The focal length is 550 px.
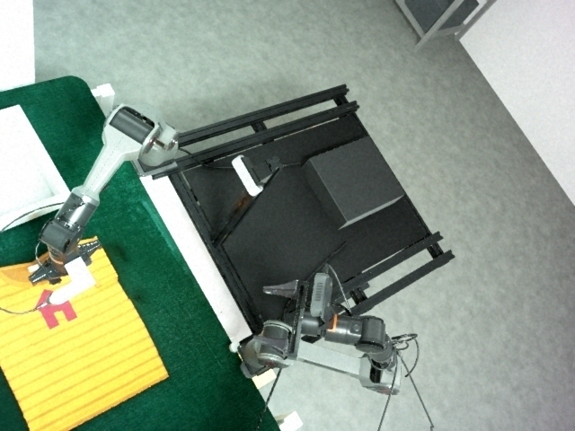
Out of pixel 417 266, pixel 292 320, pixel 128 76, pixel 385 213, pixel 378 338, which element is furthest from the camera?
pixel 417 266

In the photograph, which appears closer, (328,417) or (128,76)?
(328,417)

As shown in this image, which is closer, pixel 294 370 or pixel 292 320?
pixel 292 320

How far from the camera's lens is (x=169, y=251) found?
148.7 centimetres

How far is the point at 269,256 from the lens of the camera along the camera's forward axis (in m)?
1.58

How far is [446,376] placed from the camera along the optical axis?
253.4 cm

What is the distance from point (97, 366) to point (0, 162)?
58.2cm

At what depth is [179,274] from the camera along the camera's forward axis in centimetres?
147.2

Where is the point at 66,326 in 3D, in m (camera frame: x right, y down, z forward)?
(-0.528, 0.266, 1.310)

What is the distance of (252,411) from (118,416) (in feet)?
1.09

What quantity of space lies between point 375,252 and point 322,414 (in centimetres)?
87.7

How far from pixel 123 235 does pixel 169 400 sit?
0.44 meters

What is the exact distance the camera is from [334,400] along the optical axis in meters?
2.28

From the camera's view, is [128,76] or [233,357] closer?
[233,357]

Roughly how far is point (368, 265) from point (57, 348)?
0.91 meters

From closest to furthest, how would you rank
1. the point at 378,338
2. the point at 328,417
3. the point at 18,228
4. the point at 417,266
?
the point at 378,338 < the point at 18,228 < the point at 328,417 < the point at 417,266

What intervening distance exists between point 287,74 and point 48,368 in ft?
6.79

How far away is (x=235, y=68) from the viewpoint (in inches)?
110.38

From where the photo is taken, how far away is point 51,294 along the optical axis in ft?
3.69

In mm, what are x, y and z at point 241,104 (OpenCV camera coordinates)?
(-230, -552, 2724)

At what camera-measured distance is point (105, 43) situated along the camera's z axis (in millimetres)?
2570

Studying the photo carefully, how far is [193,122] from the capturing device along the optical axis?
257.6cm

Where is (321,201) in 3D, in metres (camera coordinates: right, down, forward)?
(0.106, -0.044, 1.717)
